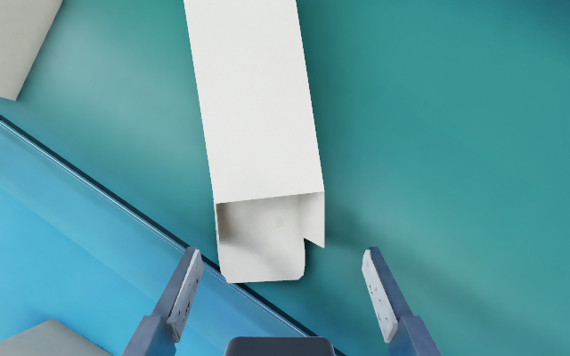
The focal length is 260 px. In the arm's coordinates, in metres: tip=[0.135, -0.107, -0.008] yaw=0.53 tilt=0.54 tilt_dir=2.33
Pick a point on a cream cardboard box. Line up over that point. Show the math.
Cream cardboard box: at (263, 182)
Where the gripper would land: (292, 236)
Offset right in the picture ≈ -0.013 m
Offset up in the picture ≈ 0.040 m
Picture right, in the arm's axes = (cos(yaw), sin(yaw)) = (cos(0.53), sin(0.53)) = (0.863, 0.506)
Picture up, in the arm's axes = (-sin(yaw), cos(yaw)) = (-0.506, 0.863)
Move = offset right × picture right + offset up × picture up = -0.013 × (0.863, 0.506) + 0.040 × (-0.506, 0.863) = (-0.031, 0.028) m
New position = tip + move = (0.135, -0.107) + (-0.031, 0.028) = (0.104, -0.079) m
Distance to move = √((-0.031)² + 0.028²) = 0.042 m
Lined up already (within 0.02 m)? 0.042 ≥ 0.02, so no
